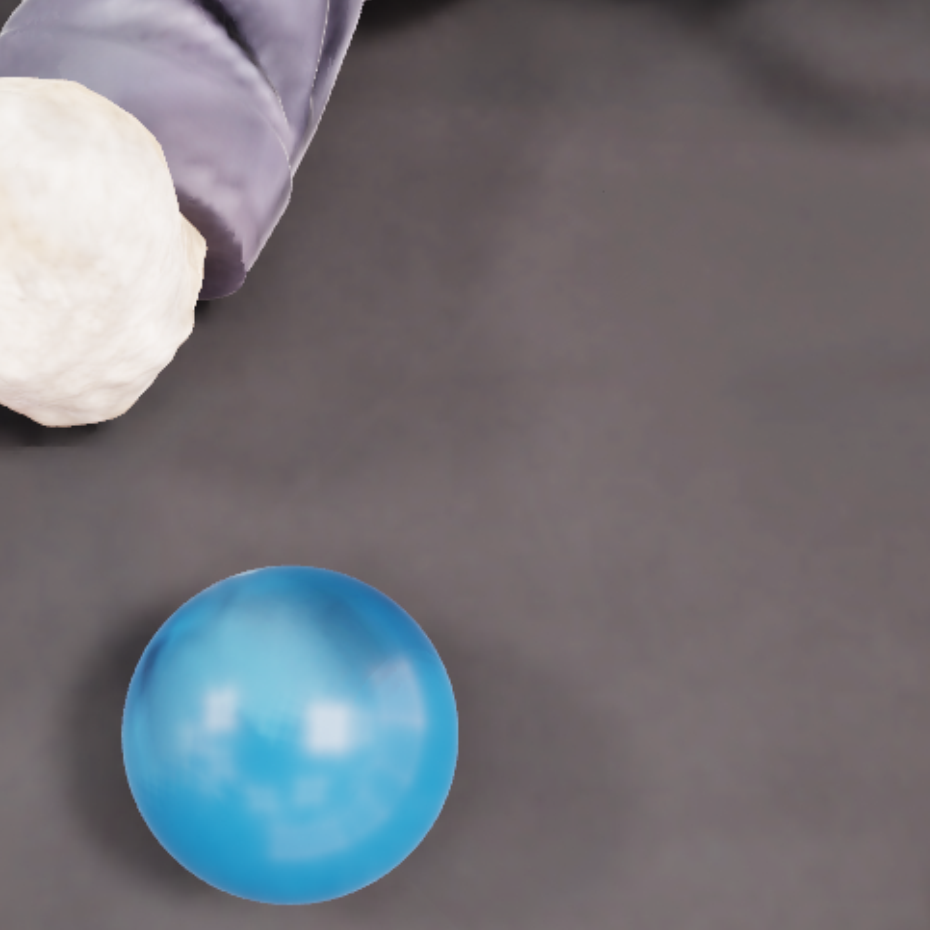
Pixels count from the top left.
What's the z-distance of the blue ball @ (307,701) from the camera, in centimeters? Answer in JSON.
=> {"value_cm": 21}
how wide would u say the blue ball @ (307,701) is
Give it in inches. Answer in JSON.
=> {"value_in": 2}
